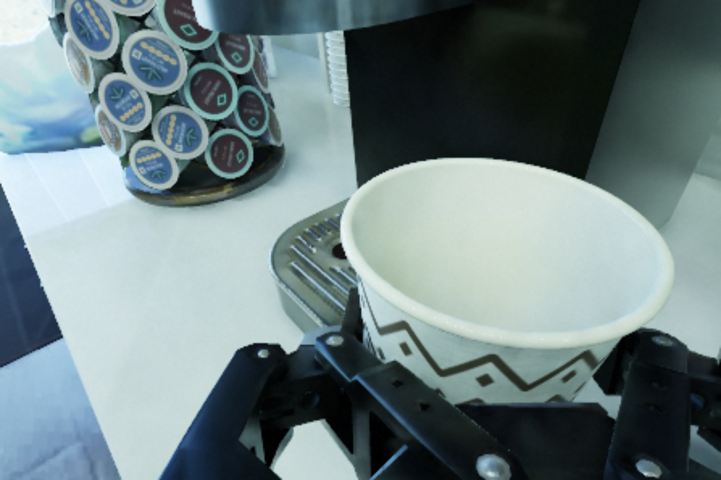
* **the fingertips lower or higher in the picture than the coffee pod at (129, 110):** lower
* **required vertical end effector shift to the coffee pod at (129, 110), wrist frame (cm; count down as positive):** -7.1
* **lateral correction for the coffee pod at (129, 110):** left
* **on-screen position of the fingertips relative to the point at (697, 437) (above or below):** above
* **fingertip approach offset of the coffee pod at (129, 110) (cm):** 26.0
